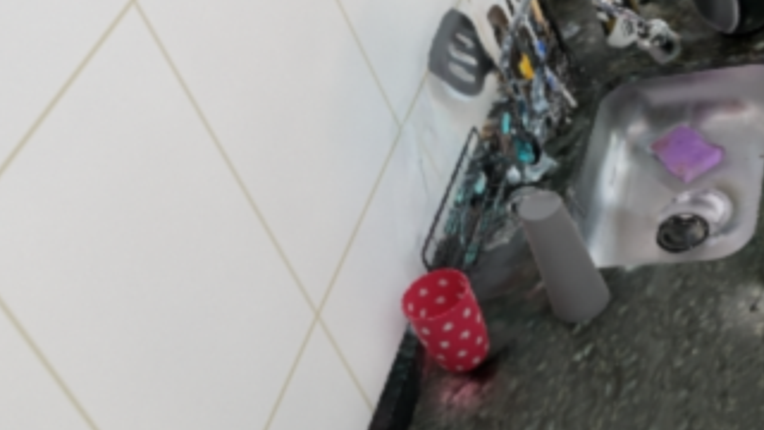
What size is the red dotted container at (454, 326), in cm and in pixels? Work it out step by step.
Actual size ≈ 13.2 cm
Edge pixels: (424, 274), (470, 367)
Size in the image = √((470 − 424)² + (367 − 274)²) = 104 px
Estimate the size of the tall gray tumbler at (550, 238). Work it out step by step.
Actual size ≈ 18.0 cm
Edge pixels: (529, 196), (589, 317)
Size in the image = √((589 − 529)² + (317 − 196)²) = 135 px
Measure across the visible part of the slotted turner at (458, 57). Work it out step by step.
Actual size ≈ 12.0 cm
Edge pixels: (439, 25), (479, 93)
Size in the image = √((479 − 439)² + (93 − 25)²) = 79 px
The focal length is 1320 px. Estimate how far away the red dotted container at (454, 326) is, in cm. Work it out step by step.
Depth = focal length × actual size / size in the image = 1320 × 13.2 / 104 = 167.5 cm
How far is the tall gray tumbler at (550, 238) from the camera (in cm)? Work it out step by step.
Depth = focal length × actual size / size in the image = 1320 × 18.0 / 135 = 176.0 cm
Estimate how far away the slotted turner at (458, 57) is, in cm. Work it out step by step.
Depth = focal length × actual size / size in the image = 1320 × 12.0 / 79 = 200.5 cm
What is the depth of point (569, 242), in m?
1.642
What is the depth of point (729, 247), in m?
1.868
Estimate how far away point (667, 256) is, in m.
1.904
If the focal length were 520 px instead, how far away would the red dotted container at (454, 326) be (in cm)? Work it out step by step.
Depth = focal length × actual size / size in the image = 520 × 13.2 / 104 = 66.0 cm
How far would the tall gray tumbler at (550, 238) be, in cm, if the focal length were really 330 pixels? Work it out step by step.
Depth = focal length × actual size / size in the image = 330 × 18.0 / 135 = 44.0 cm
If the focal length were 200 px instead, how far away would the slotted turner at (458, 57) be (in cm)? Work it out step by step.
Depth = focal length × actual size / size in the image = 200 × 12.0 / 79 = 30.4 cm
